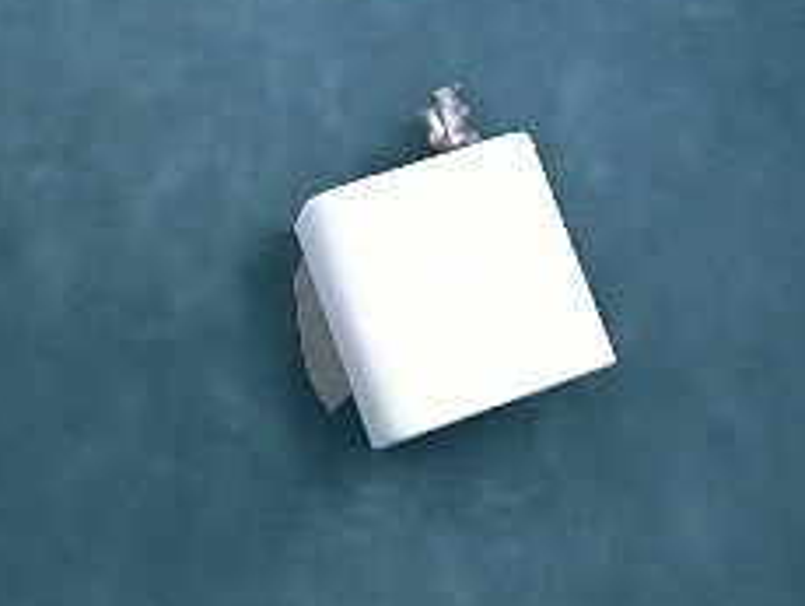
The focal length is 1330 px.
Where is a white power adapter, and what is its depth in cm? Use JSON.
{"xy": [400, 292], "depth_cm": 26.0}
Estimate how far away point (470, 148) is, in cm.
26.9
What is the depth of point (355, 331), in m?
0.260
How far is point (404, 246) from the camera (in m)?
0.262
